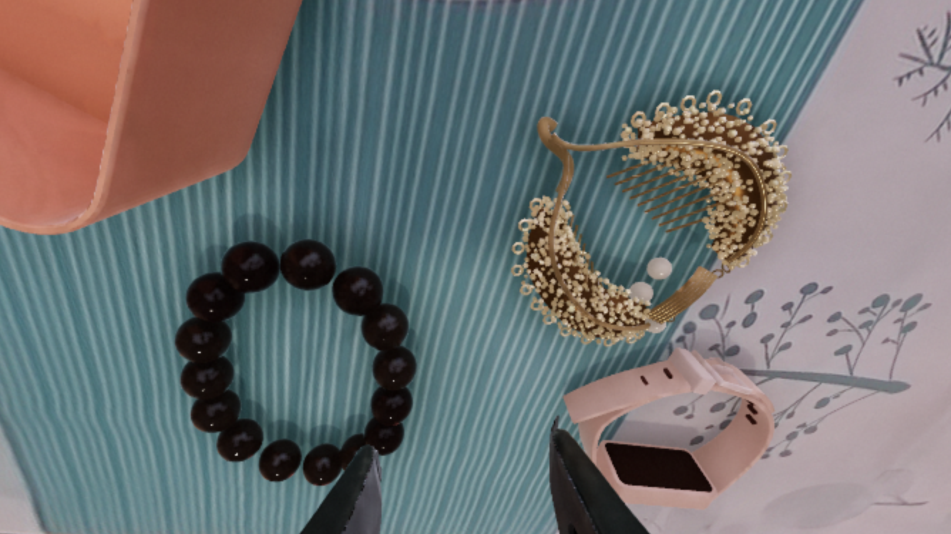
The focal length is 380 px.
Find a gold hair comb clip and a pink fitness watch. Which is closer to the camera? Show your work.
Gold hair comb clip: pixel (695, 135), depth ≈ 9.7 cm
Pink fitness watch: pixel (628, 470), depth ≈ 15.1 cm
Compare the depths: 9.7 < 15.1
Closer to the camera: gold hair comb clip
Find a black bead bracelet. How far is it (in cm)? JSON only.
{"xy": [237, 445], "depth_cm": 13.7}
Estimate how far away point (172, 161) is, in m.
0.07
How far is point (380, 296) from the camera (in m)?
0.12
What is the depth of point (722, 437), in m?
0.16
